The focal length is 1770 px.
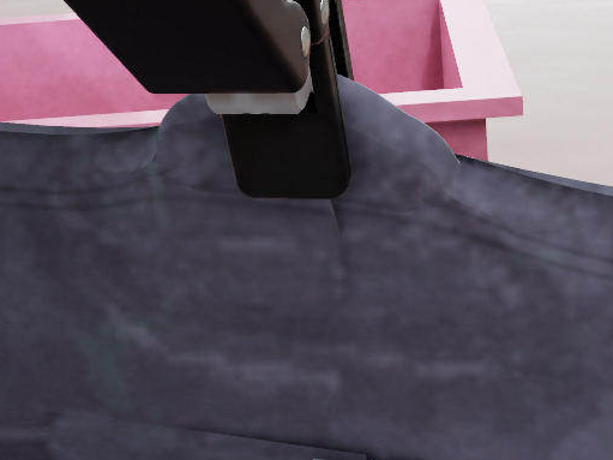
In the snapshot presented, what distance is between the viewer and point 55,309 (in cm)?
39.2

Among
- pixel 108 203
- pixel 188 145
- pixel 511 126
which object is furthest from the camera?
pixel 511 126

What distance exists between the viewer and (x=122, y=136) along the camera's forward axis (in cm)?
36.2

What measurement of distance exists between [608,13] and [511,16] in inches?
2.81

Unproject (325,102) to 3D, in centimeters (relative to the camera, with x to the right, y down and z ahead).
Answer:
(0.3, -2.3, 32.0)

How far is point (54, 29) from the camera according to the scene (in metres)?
0.958

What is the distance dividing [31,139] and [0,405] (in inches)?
2.89

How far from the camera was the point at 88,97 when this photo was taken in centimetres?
96.8

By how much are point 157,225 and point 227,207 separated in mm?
19

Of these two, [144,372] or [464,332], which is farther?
[144,372]

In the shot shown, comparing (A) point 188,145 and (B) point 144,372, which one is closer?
(A) point 188,145

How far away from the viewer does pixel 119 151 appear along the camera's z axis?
1.190 ft

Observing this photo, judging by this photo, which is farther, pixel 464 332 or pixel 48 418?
pixel 48 418

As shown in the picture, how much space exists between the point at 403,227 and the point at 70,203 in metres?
0.076

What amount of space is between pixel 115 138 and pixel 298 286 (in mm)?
48

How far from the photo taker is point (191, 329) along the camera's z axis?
38.1 cm

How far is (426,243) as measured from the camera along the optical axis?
34.4cm

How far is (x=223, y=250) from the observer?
36.3cm

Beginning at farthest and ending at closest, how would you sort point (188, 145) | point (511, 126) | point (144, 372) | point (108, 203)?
point (511, 126) > point (144, 372) > point (108, 203) > point (188, 145)

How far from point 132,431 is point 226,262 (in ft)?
0.197

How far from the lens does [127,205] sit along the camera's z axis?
1.199 feet

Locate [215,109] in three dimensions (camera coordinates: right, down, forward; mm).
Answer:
(-16, -21, 310)

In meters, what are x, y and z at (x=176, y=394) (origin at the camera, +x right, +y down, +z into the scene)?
(-0.029, 0.036, 0.392)
